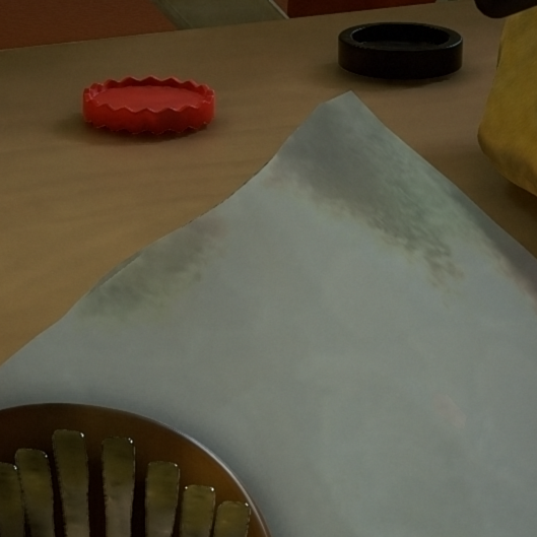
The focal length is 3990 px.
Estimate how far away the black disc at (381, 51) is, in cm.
99.8
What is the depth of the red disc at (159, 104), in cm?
96.7
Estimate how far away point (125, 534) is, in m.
0.516
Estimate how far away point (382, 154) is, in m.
0.606
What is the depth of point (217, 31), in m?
1.040
